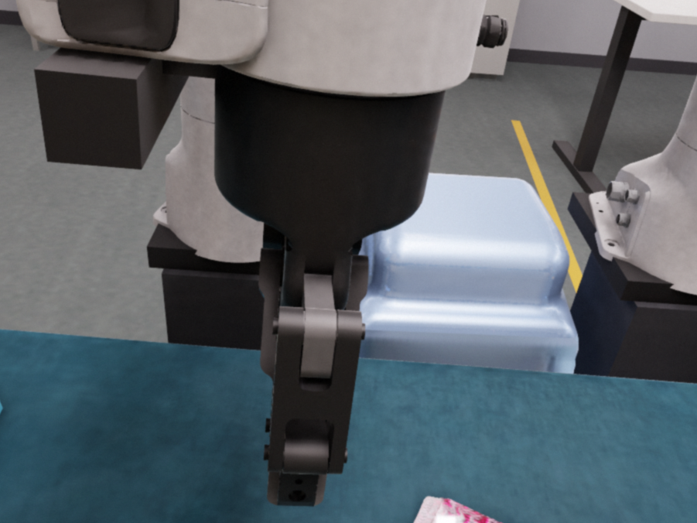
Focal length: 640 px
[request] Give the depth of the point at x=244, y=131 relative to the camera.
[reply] 19.3 cm
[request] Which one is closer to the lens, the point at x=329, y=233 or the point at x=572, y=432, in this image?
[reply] The point at x=329, y=233
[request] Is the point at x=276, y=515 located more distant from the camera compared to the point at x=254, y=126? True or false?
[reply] True
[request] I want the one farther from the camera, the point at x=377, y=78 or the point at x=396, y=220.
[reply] The point at x=396, y=220
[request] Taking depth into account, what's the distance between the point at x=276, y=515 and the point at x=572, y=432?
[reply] 24.9 cm
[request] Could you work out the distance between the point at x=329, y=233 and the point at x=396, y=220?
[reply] 2.4 cm
